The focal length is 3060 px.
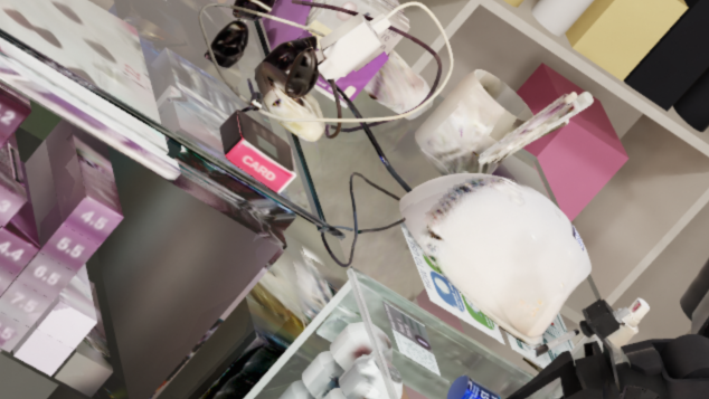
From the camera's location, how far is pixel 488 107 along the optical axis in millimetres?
3366

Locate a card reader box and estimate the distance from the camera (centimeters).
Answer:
(264, 160), 297.1 centimeters

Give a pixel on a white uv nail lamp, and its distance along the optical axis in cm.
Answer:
(487, 255), 313.0 cm

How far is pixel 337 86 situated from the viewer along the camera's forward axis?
3.255 m

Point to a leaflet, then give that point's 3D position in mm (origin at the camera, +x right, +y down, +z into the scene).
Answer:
(456, 301), at (104, 103, 3107)

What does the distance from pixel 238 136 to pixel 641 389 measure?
0.518 m

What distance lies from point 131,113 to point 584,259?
559 millimetres

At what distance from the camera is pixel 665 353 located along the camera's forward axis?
290.6 cm

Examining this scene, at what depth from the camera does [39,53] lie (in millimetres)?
2849

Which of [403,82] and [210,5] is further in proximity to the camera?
[403,82]

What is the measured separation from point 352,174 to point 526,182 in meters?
0.465

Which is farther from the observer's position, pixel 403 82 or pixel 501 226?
pixel 403 82

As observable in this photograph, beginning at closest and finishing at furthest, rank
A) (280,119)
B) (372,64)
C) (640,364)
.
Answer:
(640,364), (280,119), (372,64)

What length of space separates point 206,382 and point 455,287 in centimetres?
27.5

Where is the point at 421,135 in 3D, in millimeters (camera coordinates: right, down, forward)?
(74, -71, 3412)

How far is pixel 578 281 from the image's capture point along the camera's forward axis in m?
3.177

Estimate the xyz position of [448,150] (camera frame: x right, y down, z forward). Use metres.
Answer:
(0.105, -0.054, 3.386)

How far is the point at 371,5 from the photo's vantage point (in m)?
3.291

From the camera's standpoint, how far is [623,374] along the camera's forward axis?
2875mm

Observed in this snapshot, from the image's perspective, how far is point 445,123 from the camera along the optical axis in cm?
339.0
